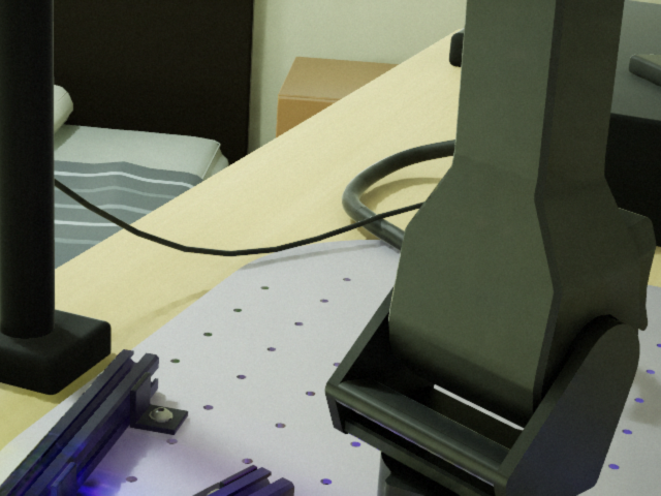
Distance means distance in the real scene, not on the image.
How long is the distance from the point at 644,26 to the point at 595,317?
2.777 ft

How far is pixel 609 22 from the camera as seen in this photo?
42.2 centimetres

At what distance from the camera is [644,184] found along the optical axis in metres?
0.927

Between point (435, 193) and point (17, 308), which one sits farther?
point (17, 308)

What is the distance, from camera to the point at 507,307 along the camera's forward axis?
1.428 ft

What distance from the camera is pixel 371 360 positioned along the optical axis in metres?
0.480

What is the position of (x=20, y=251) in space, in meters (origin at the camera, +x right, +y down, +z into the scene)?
(-0.156, 0.002, 0.672)

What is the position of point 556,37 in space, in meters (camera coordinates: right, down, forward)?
(0.068, -0.064, 0.407)

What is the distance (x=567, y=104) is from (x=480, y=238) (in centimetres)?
5.3

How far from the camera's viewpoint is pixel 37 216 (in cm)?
66.8

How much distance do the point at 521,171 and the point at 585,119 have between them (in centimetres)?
2.6

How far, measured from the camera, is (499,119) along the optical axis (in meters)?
0.429

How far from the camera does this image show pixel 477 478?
44.5cm

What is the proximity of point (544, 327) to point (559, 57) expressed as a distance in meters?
0.085

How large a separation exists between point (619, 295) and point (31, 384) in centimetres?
34.0

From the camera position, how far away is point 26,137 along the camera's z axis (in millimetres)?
651

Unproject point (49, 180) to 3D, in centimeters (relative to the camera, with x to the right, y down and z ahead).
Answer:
(-14.0, -3.4, 66.8)

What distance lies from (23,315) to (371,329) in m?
0.269

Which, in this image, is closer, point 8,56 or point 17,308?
point 8,56

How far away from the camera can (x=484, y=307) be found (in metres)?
0.442

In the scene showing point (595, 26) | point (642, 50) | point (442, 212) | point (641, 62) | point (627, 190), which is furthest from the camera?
point (642, 50)

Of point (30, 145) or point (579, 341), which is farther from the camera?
point (30, 145)

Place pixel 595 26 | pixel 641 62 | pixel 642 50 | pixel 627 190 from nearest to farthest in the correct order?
pixel 595 26, pixel 627 190, pixel 641 62, pixel 642 50
